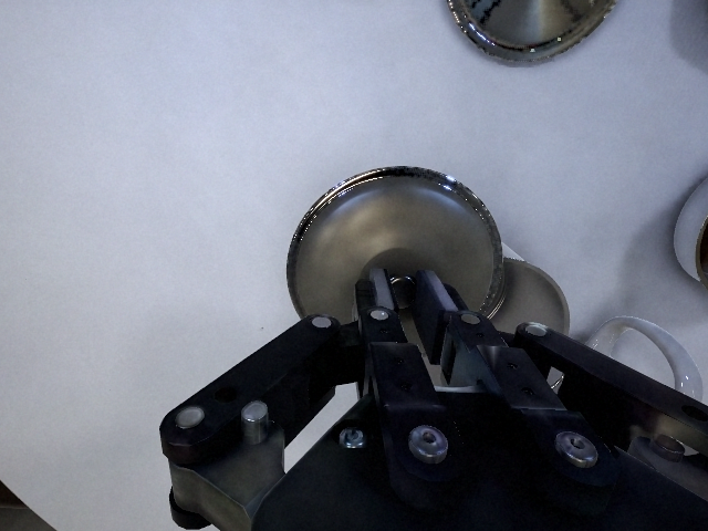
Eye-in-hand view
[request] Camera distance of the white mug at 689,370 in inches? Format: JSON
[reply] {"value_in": 9.2}
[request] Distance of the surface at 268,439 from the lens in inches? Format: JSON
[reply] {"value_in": 3.4}
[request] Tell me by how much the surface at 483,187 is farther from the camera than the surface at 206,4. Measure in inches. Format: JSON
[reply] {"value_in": 1.9}
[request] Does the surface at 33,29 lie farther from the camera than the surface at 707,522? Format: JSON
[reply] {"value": true}
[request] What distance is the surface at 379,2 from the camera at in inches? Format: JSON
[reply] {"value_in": 8.7}
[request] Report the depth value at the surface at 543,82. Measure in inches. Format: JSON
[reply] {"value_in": 9.5}
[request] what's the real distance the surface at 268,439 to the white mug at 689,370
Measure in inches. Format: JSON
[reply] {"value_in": 9.8}
